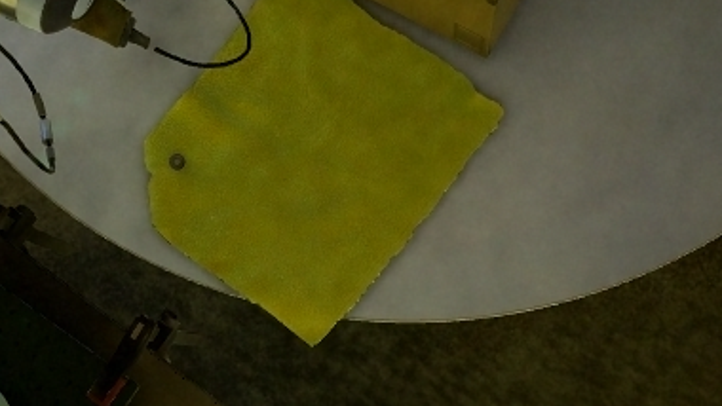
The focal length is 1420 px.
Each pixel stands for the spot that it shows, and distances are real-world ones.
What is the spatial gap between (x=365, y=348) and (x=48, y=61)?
863 millimetres

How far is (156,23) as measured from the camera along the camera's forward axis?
1713mm

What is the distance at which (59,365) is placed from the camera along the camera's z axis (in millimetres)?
1631

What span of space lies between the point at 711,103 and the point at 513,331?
0.781 m

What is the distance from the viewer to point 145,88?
1.703 metres

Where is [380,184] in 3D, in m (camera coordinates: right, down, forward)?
(0.023, -0.021, 1.667)

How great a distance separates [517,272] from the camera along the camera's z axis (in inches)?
64.94

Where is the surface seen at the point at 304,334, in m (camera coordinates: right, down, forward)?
(-0.065, 0.152, 1.647)

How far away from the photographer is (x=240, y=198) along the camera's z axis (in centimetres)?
167.4

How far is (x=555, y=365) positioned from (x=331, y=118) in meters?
0.836

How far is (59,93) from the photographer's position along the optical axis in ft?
5.601

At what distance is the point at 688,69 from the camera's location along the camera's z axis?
1.673m

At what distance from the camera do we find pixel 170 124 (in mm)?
1690

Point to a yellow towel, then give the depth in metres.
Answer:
(341,190), 1.669 metres

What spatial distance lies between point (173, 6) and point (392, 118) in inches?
11.83
